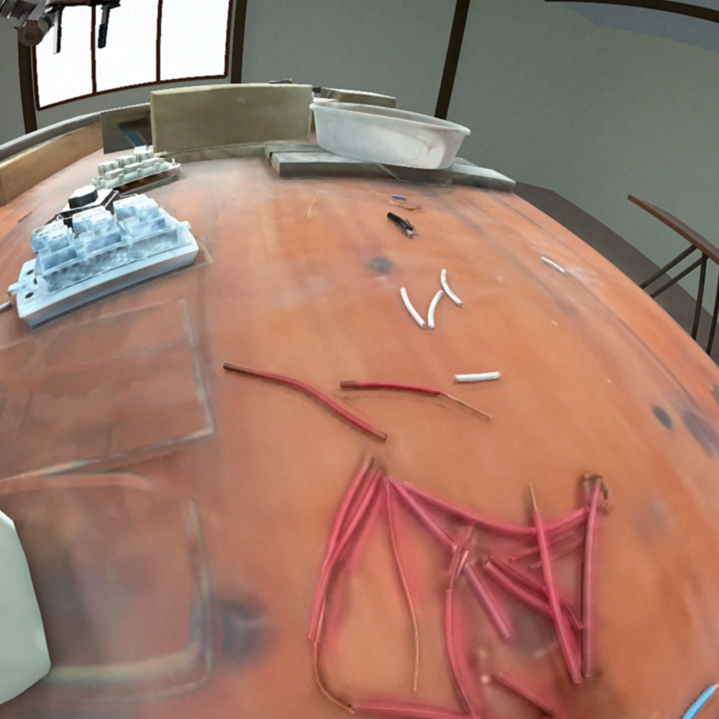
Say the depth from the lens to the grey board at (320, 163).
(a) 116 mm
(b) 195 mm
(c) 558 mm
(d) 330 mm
d
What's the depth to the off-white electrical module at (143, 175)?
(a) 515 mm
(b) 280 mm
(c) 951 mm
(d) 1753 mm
b
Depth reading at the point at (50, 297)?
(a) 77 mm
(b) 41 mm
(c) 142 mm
c
